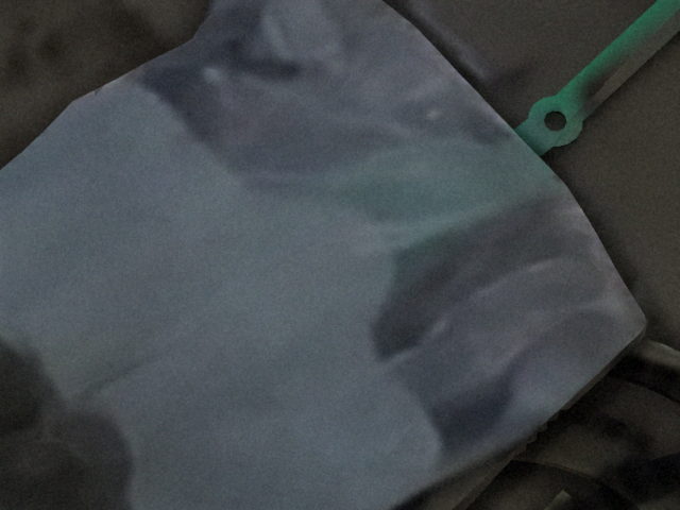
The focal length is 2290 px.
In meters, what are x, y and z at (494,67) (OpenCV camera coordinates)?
(0.037, -0.044, 0.542)

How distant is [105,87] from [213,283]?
0.06 m

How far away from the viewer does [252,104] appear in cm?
52.4

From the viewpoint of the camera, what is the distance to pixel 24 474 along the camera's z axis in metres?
0.49

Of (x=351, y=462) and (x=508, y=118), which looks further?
(x=508, y=118)

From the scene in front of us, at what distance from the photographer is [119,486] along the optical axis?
0.49m

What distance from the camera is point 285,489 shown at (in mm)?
486

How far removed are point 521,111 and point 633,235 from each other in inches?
1.58

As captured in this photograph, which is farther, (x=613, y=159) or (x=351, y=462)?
(x=613, y=159)

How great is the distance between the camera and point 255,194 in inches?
20.21

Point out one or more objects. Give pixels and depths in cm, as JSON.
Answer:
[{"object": "green gasket", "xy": [577, 99], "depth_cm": 53.7}]

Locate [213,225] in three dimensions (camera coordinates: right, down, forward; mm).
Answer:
(-28, -7, 509)

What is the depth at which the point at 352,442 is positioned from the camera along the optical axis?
0.49m

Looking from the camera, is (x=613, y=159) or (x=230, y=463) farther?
(x=613, y=159)

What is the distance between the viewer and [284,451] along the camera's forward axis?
1.602 ft

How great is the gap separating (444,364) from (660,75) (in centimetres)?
9.8

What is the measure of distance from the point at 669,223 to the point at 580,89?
38mm

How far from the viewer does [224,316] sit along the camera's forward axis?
0.50 m
